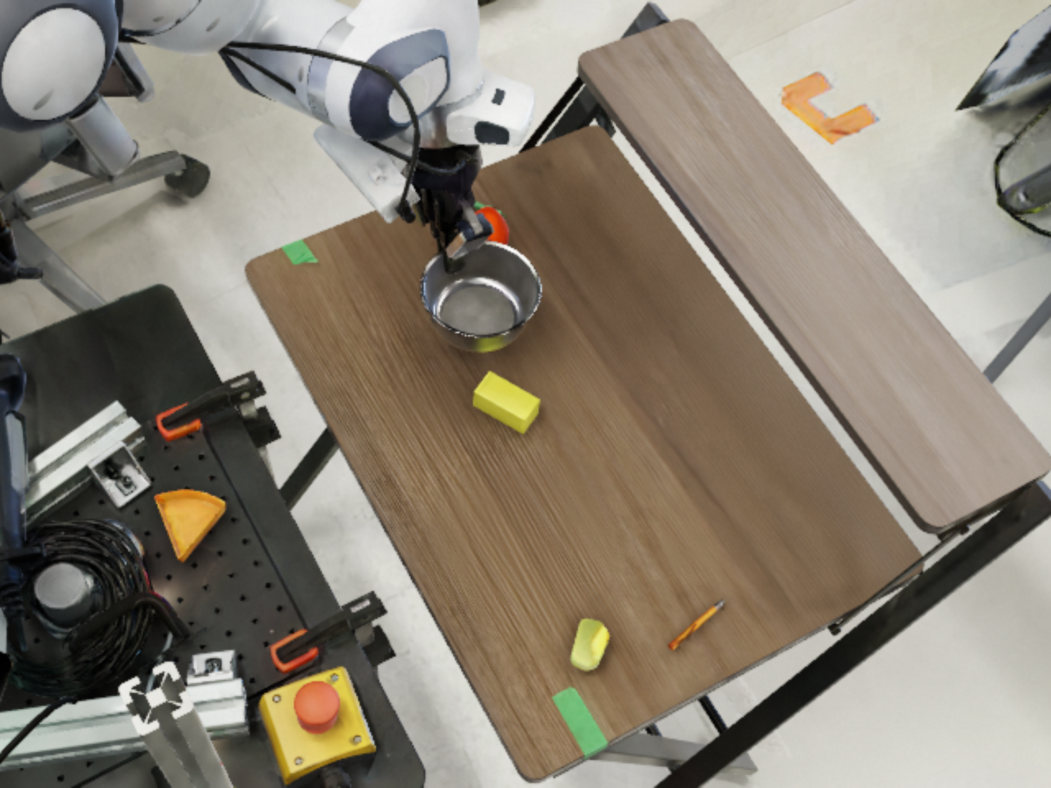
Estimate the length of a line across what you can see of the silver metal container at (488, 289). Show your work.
Physical size ≈ 11.6 cm
Opposite edges: (427, 310), (540, 283)
Apparent size = √((540 − 427)² + (310 − 283)²) = 116 px
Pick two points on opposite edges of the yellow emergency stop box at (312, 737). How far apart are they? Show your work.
Physical size ≈ 8.4 cm
Opposite edges: (272, 752), (366, 719)
Apparent size = √((366 − 272)² + (752 − 719)²) = 100 px
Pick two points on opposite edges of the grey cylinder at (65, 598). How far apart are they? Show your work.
Physical size ≈ 6.1 cm
Opposite edges: (39, 570), (87, 621)
Apparent size = √((87 − 39)² + (621 − 570)²) = 70 px
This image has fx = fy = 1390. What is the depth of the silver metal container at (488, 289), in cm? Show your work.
Depth = focal length × physical size / apparent size = 1390 × 11.6 / 116 = 139.0 cm
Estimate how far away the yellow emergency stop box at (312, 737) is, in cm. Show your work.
Depth = focal length × physical size / apparent size = 1390 × 8.4 / 100 = 116.8 cm
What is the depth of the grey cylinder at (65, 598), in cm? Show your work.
Depth = focal length × physical size / apparent size = 1390 × 6.1 / 70 = 121.1 cm
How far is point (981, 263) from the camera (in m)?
2.42
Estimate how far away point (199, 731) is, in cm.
73.3
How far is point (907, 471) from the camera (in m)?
1.24
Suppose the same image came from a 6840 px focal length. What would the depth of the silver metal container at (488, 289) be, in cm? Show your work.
Depth = focal length × physical size / apparent size = 6840 × 11.6 / 116 = 684.0 cm
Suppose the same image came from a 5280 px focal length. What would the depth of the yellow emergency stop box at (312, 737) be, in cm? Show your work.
Depth = focal length × physical size / apparent size = 5280 × 8.4 / 100 = 443.5 cm
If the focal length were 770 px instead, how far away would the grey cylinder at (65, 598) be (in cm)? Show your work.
Depth = focal length × physical size / apparent size = 770 × 6.1 / 70 = 67.1 cm
